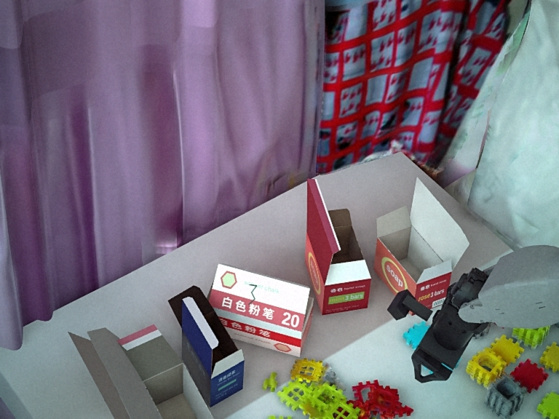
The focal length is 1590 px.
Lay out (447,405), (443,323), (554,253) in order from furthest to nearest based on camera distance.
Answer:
1. (447,405)
2. (443,323)
3. (554,253)

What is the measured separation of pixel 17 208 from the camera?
2.514m

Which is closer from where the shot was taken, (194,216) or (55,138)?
(55,138)

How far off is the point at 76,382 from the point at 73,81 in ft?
1.729

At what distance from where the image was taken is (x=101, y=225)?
2.701m

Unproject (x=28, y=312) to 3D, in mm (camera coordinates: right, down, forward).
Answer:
(-428, 176, 2712)

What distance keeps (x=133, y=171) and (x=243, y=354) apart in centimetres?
36.2

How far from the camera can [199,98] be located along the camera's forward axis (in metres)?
2.655

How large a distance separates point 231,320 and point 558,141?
66.5 cm

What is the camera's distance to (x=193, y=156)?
2.762 meters

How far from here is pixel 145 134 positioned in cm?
265.1

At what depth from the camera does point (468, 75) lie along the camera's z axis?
2976 millimetres

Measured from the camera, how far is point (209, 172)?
278.7 cm

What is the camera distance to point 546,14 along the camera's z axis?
287.8 centimetres

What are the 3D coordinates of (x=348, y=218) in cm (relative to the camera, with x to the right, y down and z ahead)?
(12.0, 1.6, 278.2)

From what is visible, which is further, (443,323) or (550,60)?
(550,60)

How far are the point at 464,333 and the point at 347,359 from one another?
301 millimetres
